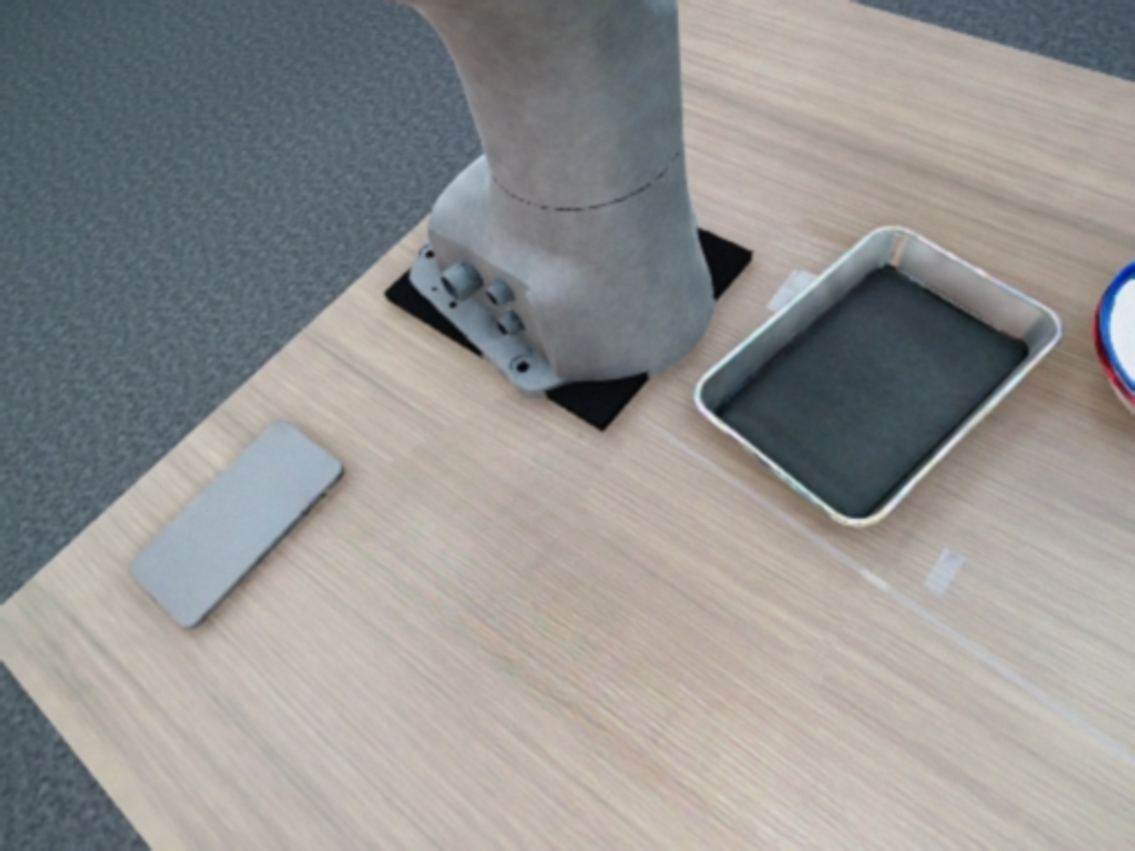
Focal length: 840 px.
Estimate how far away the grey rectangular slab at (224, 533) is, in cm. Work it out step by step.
Real size ≈ 13.4 cm
Edges: (156, 602), (315, 443)
Apparent size = √((315 − 156)² + (602 − 443)²) = 225 px
Depth = focal length × real size ÷ apparent size = 840 × 13.4 ÷ 225 = 50.0 cm
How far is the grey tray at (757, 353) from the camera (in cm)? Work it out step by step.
Real size ≈ 13.6 cm
Edges: (804, 288), (957, 445)
Apparent size = √((957 − 804)² + (445 − 288)²) = 219 px
Depth = focal length × real size ÷ apparent size = 840 × 13.6 ÷ 219 = 52.2 cm
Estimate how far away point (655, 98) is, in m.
0.402
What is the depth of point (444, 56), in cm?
203.0
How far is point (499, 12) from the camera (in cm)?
32.0
